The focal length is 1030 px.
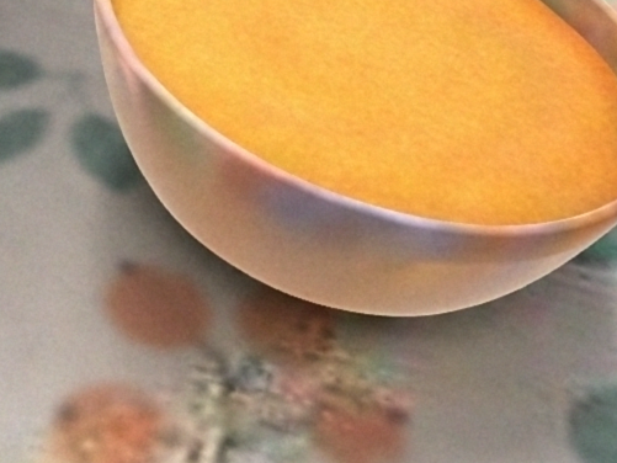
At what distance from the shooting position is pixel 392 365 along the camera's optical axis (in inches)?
8.23

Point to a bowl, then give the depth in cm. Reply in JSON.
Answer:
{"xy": [318, 266], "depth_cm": 17.5}

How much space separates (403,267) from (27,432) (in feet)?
0.230

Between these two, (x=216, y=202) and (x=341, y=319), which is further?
(x=341, y=319)

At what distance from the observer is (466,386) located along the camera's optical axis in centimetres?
21.1

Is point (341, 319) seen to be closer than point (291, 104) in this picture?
No

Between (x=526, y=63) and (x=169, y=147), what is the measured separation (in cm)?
8.6

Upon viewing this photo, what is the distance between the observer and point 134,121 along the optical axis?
17.9 cm

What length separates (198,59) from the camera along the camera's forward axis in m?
0.190

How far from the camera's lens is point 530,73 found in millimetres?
217

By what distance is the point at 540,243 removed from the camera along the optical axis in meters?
0.170

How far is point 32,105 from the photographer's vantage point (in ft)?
0.773

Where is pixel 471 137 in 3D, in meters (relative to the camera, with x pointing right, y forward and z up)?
(0.030, 0.194, 0.018)

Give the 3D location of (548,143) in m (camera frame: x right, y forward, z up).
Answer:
(0.046, 0.200, 0.017)

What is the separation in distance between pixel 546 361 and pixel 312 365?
0.053 meters

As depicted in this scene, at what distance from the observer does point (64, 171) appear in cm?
22.3

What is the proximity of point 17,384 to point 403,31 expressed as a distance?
0.106m
